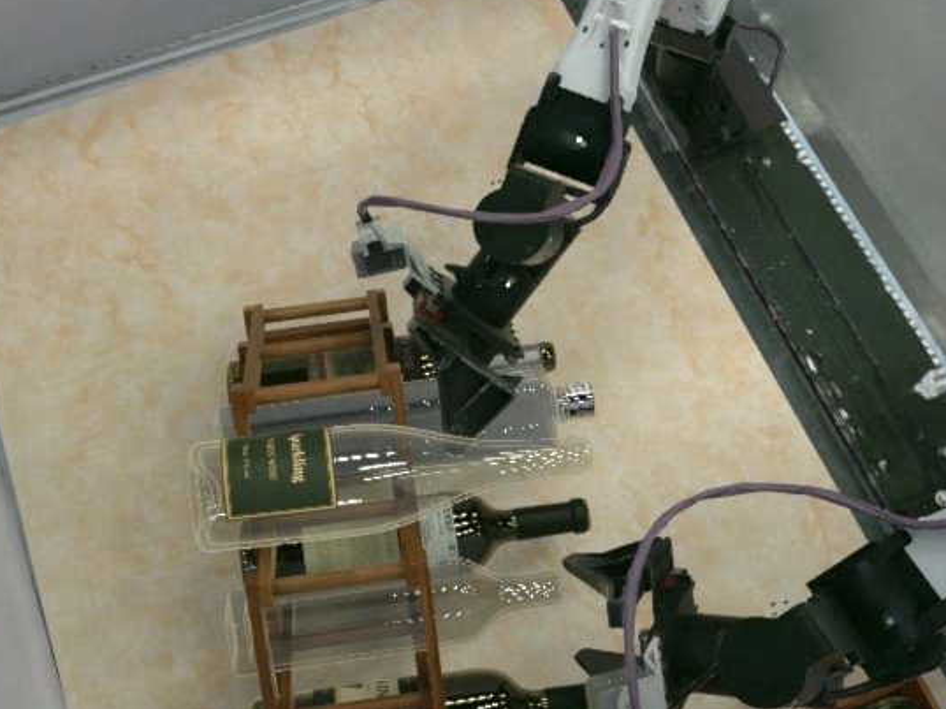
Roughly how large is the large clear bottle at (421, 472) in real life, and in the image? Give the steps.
True size ≈ 29.8 cm
Opposite edges: (190, 498), (592, 453)
Apparent size = sqrt((592 - 190)^2 + (498 - 453)^2) = 405 px
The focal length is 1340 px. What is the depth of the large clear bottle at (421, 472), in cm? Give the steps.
Distance from the camera = focal length * true size / apparent size = 1340 * 29.8 / 405 = 98.6 cm
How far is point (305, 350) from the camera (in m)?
1.122
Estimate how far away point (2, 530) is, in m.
1.168
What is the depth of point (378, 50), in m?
1.476
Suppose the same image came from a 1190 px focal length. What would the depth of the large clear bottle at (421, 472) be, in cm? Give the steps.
Distance from the camera = focal length * true size / apparent size = 1190 * 29.8 / 405 = 87.6 cm
